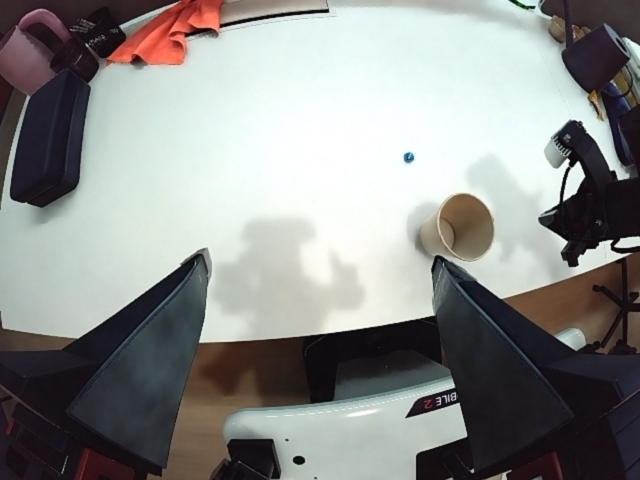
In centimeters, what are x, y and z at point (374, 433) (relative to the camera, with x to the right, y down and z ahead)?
(7.9, 28.2, 33.4)

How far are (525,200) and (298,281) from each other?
390 mm

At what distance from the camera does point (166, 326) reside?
0.069 meters

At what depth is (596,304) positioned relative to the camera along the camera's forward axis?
1.075 metres

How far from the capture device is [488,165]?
381 millimetres

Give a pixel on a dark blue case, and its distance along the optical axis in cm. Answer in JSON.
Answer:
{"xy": [46, 168], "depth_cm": 29.6}

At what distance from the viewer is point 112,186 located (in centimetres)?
37.6

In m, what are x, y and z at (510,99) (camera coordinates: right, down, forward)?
(0.363, -0.268, 0.398)

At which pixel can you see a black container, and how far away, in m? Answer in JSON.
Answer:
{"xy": [106, 53], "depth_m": 0.413}

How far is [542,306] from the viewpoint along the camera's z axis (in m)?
1.080

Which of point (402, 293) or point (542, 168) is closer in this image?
point (402, 293)

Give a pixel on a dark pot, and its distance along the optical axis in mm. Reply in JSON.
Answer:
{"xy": [81, 59], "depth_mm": 345}

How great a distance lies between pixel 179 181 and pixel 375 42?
1.346 ft

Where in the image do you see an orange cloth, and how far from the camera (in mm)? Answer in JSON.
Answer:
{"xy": [162, 35], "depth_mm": 397}

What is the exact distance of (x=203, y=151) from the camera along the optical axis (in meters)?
0.382

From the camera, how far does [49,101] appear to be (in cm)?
30.9

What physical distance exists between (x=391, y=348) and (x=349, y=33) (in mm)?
954

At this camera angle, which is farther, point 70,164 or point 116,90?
point 116,90

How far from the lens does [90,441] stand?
1.39 inches

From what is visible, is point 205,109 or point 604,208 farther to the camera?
point 205,109

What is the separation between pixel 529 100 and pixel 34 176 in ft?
3.063

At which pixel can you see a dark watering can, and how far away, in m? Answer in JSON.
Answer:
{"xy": [576, 60], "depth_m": 0.376}
